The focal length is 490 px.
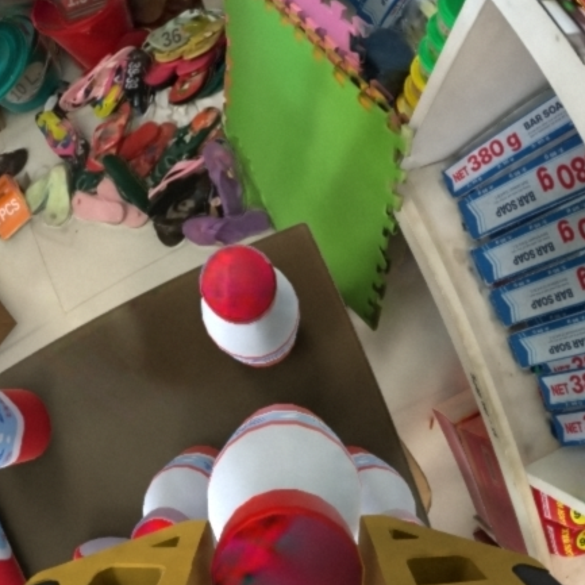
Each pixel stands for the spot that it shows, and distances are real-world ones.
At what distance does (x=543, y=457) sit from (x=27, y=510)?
2.432 feet

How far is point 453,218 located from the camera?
75.8 cm

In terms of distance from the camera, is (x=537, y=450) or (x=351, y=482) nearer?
(x=351, y=482)

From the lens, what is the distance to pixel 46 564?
27.6cm

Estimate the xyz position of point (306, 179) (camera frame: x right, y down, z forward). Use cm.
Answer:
(2.6, -23.1, 98.4)

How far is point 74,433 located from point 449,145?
2.087 ft

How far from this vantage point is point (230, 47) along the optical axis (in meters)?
1.050

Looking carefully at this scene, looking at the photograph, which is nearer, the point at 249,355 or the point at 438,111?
the point at 249,355

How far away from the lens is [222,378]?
0.292 m

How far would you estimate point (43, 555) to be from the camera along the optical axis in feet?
0.908

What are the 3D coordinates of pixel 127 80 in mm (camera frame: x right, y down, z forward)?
(-440, -612, 1248)

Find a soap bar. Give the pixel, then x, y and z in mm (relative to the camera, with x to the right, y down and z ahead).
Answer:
[570,395], at (429, 135, 663)

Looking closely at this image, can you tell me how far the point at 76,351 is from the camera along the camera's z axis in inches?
11.63

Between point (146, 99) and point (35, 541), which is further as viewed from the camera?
point (146, 99)

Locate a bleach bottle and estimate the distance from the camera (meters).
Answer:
(288, 495), 0.080 meters

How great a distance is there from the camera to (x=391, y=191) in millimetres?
718

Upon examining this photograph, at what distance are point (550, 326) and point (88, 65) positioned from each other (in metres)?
1.421

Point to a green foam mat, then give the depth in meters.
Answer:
(288,145), 0.985 meters

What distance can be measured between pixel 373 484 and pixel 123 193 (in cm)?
123.4

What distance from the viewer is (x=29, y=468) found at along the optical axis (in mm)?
285
